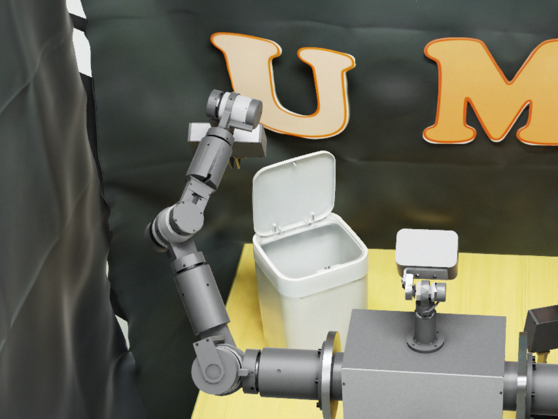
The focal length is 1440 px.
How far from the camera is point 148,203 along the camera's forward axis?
3.551 metres

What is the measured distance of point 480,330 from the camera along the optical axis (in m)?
2.607

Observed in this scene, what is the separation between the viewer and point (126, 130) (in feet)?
11.096

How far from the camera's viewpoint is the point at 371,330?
2626mm

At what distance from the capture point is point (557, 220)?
350.0cm

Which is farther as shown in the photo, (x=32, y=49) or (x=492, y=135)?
(x=492, y=135)

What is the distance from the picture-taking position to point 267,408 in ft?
10.564

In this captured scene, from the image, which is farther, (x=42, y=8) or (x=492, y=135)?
(x=492, y=135)

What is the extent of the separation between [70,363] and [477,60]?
1.168m

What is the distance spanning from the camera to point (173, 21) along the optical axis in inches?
128.92

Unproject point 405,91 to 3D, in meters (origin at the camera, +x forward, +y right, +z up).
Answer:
(3.248, 0.287, 0.266)

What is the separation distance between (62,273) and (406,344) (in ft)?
3.188

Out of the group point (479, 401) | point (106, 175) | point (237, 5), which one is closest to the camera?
point (479, 401)

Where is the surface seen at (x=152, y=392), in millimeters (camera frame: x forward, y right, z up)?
(3888, -343, -494)

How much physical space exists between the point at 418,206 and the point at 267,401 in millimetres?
636

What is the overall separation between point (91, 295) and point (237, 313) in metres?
0.357

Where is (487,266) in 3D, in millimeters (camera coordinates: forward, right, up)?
(3607, 523, -142)

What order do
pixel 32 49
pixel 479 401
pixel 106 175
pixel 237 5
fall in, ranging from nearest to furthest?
pixel 479 401 < pixel 32 49 < pixel 237 5 < pixel 106 175

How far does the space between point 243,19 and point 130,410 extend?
3.801ft

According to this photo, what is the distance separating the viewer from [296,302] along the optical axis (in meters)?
3.155

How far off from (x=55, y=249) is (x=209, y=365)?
2.211 feet

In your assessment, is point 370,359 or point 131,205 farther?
point 131,205

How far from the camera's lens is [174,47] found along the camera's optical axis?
130.20 inches
